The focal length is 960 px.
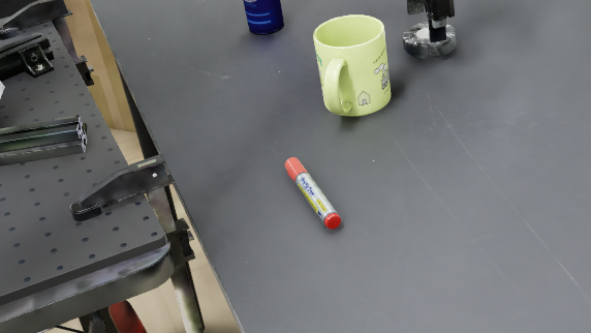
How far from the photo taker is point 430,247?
94.6 cm

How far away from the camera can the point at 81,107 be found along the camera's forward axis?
1157 mm

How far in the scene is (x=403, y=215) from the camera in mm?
995

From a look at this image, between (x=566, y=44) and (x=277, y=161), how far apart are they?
1.397 feet

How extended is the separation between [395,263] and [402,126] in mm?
250

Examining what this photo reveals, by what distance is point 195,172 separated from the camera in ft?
3.686

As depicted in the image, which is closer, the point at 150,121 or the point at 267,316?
the point at 267,316

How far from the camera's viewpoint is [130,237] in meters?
0.920

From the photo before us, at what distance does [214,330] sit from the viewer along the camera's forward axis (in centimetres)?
201.6

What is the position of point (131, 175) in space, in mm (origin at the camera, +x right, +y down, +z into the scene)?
(-160, 9, 957)

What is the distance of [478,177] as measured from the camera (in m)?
1.030

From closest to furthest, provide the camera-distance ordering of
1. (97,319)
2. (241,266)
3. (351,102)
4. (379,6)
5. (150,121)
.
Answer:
(97,319) < (241,266) < (351,102) < (150,121) < (379,6)

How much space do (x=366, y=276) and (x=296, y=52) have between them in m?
0.493

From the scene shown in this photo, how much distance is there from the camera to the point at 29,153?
1.059 metres

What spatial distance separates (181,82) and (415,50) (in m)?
0.318

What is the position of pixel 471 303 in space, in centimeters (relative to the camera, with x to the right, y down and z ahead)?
(16.2, 12.6, 87.1)
